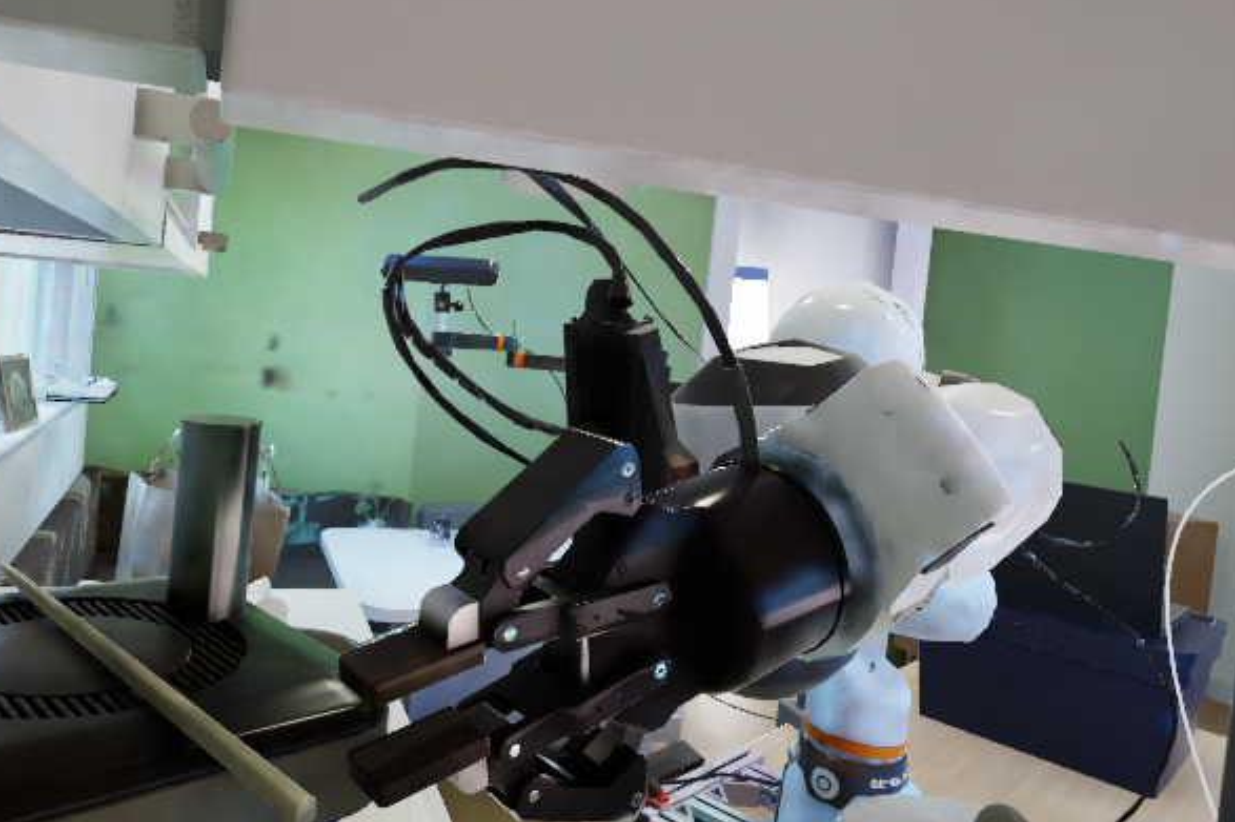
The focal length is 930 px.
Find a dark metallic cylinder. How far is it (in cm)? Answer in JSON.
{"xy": [221, 497], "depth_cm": 36.9}
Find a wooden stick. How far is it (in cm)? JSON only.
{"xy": [150, 686], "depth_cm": 28.7}
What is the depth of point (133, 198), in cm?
34.3
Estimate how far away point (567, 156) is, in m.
0.109
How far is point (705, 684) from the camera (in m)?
0.328
